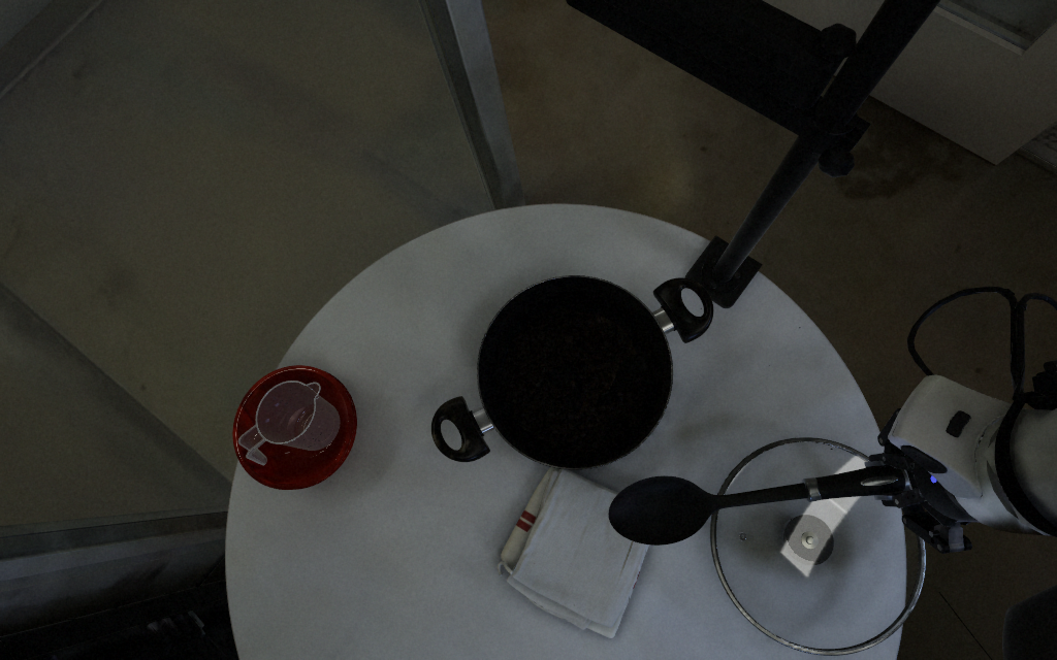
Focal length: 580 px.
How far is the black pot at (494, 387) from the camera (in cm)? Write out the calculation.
Physical size ≈ 25.8 cm
Edges: (570, 470), (574, 275)
Size in pixels = √((574 − 570)² + (470 − 275)²) = 195 px
Depth = focal length × physical size / size in pixels = 580 × 25.8 / 195 = 76.7 cm
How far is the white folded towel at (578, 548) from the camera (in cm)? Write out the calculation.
Physical size ≈ 17.2 cm
Edges: (549, 613), (606, 487)
Size in pixels = √((606 − 549)² + (613 − 487)²) = 138 px
Depth = focal length × physical size / size in pixels = 580 × 17.2 / 138 = 72.3 cm
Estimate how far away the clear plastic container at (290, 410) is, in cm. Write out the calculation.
Physical size ≈ 8.5 cm
Edges: (276, 385), (293, 447)
Size in pixels = √((293 − 276)² + (447 − 385)²) = 64 px
Depth = focal length × physical size / size in pixels = 580 × 8.5 / 64 = 77.0 cm
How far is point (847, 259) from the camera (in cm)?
157.0
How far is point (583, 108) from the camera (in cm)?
174.5
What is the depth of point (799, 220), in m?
1.607
